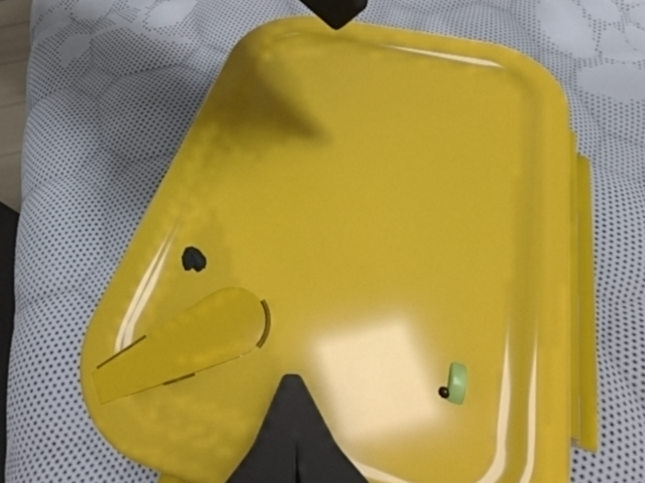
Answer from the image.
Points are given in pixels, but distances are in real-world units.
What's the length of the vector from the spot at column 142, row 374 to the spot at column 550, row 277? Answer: Estimated: 129 mm.
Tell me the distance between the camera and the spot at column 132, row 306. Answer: 121 mm from the camera.
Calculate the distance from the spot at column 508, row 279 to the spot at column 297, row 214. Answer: Around 71 mm.
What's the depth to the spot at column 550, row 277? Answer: Depth: 133 mm.
